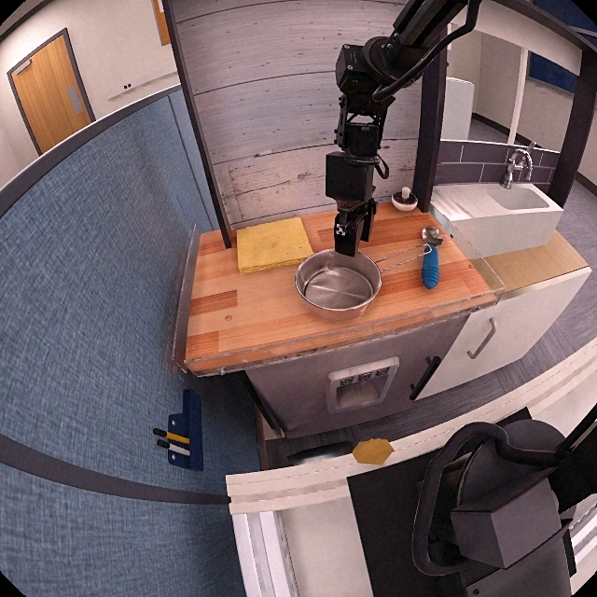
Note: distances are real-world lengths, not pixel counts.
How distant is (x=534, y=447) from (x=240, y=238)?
0.44 metres

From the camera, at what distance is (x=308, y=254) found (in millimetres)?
380

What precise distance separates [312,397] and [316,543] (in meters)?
0.28

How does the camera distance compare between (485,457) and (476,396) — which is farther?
(476,396)

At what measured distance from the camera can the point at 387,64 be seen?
5.65 inches

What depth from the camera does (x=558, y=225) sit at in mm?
1193

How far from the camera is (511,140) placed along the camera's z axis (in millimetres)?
382

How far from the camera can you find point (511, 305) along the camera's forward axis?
0.41 m

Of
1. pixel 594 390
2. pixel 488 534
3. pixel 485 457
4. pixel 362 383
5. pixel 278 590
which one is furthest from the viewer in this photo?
pixel 362 383

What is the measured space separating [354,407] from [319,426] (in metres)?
0.16

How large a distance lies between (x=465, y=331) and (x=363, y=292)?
0.26 meters

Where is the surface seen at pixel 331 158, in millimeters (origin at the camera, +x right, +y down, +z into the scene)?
(35, -147, 265)

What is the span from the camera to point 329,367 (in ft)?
1.27

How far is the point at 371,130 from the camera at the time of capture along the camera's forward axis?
234mm

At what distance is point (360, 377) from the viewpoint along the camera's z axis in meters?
0.40

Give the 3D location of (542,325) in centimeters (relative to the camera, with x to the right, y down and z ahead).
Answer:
(65.3, 7.1, 54.2)

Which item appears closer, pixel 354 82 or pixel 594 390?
pixel 354 82
